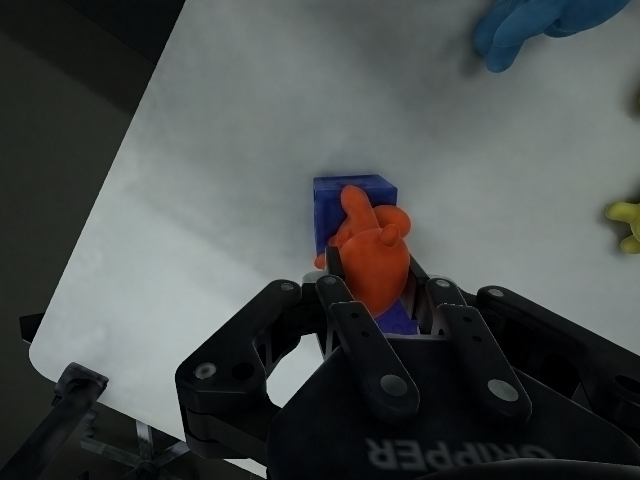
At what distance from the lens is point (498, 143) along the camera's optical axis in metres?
0.245

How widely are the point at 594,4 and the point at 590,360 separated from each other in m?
0.155

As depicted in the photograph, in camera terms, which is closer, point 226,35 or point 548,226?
point 226,35

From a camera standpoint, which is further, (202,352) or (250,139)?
(250,139)

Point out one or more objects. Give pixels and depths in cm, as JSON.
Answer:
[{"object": "orange toy", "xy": [366, 242], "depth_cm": 14.4}]

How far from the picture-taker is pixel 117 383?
0.325 m

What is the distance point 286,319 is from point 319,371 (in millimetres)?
36

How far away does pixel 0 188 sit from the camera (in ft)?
3.084

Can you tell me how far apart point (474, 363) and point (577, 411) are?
24 mm

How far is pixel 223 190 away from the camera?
0.248m

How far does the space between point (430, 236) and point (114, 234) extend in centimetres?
28.6

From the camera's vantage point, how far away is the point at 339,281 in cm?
12.3

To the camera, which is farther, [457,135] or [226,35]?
[457,135]

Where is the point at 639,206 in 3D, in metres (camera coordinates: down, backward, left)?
(-0.026, -0.255, -0.249)

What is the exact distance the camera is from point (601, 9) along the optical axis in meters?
0.144

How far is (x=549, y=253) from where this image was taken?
28.5 centimetres

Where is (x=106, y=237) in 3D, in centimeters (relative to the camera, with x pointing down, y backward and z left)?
(-0.2, -25.8, 19.7)

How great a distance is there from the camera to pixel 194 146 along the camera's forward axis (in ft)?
0.765
